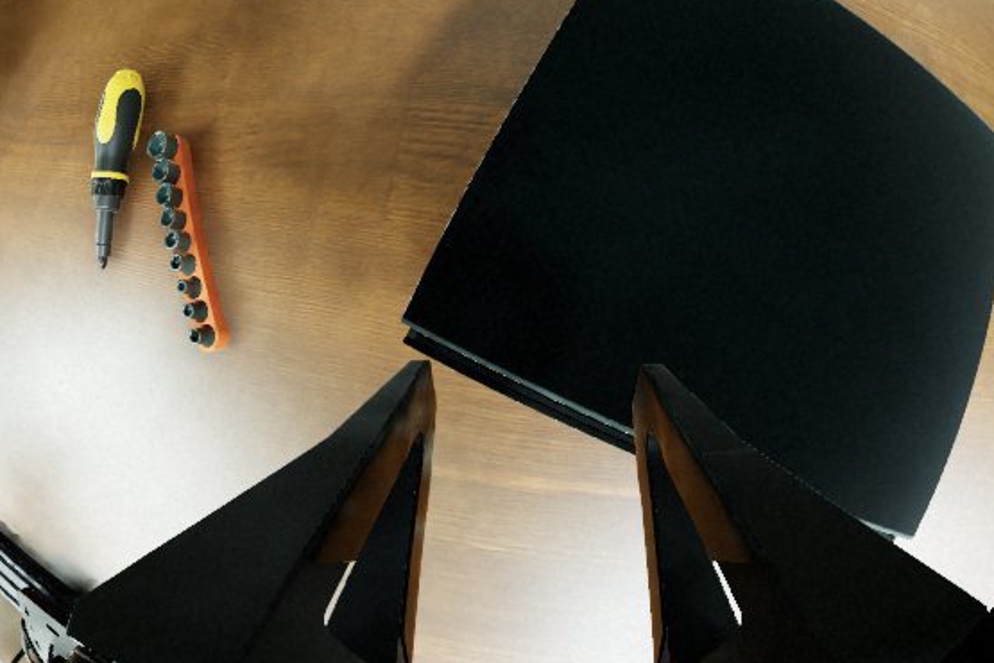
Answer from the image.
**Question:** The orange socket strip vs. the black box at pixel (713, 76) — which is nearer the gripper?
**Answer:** the black box

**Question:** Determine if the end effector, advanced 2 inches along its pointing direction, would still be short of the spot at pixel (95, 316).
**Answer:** yes

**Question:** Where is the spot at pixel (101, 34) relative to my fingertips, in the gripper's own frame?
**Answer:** left by 12.7 inches, up by 4.3 inches, forward by 8.3 inches

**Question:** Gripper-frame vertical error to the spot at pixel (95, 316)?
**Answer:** down by 2.2 inches

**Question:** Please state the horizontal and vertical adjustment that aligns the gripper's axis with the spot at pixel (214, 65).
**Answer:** left by 7.5 inches, up by 2.4 inches

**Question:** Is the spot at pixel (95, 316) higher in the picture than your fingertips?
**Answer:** yes

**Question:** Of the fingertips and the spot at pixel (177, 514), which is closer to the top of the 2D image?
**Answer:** the fingertips

